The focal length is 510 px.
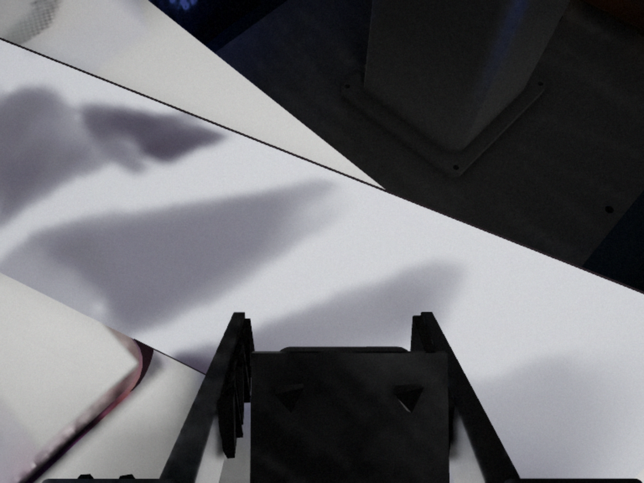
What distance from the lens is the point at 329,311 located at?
0.624ft

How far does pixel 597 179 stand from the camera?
23.39 inches

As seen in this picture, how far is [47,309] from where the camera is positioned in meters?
0.193

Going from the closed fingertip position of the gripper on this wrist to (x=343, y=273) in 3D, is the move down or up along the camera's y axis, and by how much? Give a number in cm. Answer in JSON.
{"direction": "up", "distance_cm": 2.2}

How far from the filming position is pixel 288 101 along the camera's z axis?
0.642 metres

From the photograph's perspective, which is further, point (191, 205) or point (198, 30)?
point (198, 30)

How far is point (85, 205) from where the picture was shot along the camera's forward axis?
20.9cm

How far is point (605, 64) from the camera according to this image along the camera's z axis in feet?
2.181

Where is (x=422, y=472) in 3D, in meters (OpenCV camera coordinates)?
(0.014, 0.031, 0.069)

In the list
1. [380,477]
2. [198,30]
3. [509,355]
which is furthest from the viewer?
[198,30]

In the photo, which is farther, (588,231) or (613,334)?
(588,231)

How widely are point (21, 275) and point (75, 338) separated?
3.4 cm

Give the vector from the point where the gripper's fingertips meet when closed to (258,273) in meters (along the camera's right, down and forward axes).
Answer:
(-0.028, -0.022, 0.018)

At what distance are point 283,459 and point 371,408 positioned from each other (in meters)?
0.014

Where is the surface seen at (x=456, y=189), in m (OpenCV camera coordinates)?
(0.155, -0.060, 0.589)

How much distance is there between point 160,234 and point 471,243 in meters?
0.123

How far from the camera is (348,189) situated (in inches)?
8.34

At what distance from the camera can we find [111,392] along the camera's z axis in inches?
7.10

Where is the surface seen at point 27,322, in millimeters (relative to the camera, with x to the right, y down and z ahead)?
(-110, 30, 191)

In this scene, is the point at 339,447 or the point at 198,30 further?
the point at 198,30

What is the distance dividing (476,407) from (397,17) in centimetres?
45.9

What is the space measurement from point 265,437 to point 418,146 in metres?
0.560

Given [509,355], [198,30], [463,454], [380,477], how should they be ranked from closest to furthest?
1. [380,477]
2. [463,454]
3. [509,355]
4. [198,30]

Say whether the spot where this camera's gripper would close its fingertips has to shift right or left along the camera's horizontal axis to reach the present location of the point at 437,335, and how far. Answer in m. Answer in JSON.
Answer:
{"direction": "right", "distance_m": 0.032}

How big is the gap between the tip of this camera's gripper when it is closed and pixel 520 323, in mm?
70

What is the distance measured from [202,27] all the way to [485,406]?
0.701 metres

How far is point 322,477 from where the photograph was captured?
0.228ft
